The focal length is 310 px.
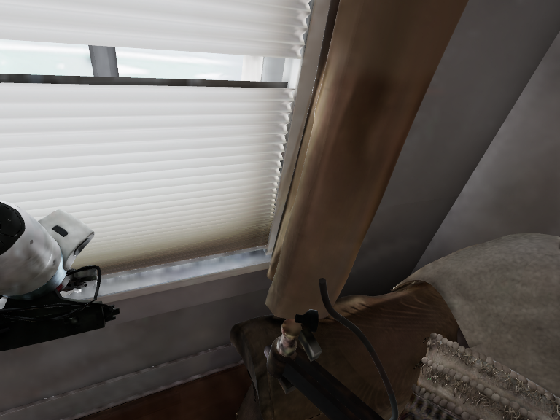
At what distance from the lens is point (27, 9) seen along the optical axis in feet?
1.16

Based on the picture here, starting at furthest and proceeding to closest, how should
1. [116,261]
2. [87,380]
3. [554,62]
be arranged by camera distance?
[87,380] > [554,62] > [116,261]

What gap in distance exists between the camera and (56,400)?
3.300ft

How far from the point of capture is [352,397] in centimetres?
23.7

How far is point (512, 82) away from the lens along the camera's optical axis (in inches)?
38.13

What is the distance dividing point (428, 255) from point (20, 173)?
146.0 cm

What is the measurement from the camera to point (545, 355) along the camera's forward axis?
675mm

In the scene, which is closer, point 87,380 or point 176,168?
point 176,168

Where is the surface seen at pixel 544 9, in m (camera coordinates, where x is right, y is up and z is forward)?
(0.710, 0.537, 0.838)

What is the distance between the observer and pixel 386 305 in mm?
855

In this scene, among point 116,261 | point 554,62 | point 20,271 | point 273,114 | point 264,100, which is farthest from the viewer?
point 554,62

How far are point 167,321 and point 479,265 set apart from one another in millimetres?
929

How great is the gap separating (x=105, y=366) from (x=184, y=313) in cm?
31.0

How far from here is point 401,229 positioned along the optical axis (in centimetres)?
123.9

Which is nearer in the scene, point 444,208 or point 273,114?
point 273,114

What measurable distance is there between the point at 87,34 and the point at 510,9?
0.96 metres

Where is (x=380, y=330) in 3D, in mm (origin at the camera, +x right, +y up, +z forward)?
(247, -297, 768)

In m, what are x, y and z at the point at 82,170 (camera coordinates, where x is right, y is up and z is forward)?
(-0.310, 0.062, 0.490)

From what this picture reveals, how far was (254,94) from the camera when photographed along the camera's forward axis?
1.757 ft

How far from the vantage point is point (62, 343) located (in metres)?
0.88

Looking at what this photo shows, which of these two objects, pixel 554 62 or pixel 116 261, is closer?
pixel 116 261

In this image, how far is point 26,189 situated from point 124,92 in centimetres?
20.8

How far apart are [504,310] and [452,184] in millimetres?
571
